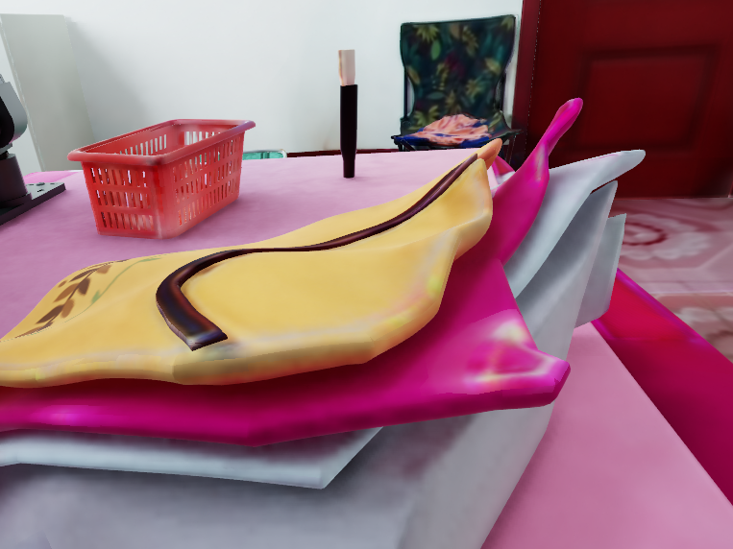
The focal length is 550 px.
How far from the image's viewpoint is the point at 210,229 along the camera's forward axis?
23.61 inches

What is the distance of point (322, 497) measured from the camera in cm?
15.0

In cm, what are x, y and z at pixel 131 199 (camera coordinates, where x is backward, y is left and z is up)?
(-56.0, 24.9, 7.9)

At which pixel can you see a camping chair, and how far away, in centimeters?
(449, 59), 219.2 centimeters

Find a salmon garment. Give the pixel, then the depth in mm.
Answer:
(431, 132), 2108 mm

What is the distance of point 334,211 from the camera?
0.643m

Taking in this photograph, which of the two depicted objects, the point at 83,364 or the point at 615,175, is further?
the point at 615,175

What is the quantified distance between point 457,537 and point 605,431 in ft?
0.462

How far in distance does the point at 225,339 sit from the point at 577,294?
0.564ft

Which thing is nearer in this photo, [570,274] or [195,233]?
[570,274]

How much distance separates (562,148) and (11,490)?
7.782ft

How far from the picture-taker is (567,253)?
26.0 centimetres

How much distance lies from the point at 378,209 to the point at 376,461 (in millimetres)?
177

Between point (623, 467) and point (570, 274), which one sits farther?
point (623, 467)

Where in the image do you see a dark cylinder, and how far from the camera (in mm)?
(345, 59), 714 mm

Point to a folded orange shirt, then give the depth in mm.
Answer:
(251, 323), 147 mm

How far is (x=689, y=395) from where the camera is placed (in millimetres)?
316

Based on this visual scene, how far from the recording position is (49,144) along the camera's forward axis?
2022 mm

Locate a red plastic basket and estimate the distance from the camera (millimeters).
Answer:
[163,217], 560 millimeters

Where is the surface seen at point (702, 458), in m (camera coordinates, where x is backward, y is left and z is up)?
(-0.271, -0.160, -0.089)

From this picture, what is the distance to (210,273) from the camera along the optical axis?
7.54 inches

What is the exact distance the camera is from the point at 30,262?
0.527 m
